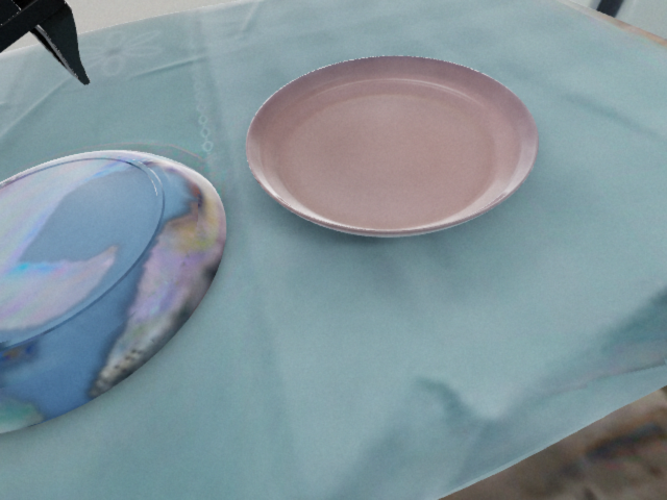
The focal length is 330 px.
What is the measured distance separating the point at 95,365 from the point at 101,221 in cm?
10.8

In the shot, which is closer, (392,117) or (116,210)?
(116,210)

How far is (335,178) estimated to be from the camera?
0.294m

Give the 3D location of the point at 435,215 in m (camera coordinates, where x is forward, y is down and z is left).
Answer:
(0.260, -0.028, -0.081)

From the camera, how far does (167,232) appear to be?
235 mm

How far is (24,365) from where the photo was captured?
188 mm

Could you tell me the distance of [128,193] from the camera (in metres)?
0.262

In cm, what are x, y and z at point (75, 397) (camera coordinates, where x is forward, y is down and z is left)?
(19.6, 8.9, 15.5)

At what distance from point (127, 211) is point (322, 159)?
0.554ft

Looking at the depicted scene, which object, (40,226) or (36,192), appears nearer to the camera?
(40,226)

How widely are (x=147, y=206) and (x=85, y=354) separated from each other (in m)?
0.111

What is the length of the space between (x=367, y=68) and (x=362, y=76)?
10 millimetres

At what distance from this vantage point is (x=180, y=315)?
0.735ft

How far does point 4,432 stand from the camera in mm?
194

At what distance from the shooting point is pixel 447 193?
27.3cm

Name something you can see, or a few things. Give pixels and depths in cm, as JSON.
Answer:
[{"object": "pink plate", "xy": [342, 146], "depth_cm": 32.1}]

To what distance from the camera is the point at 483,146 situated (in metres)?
0.303

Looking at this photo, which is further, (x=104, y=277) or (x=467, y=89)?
(x=467, y=89)
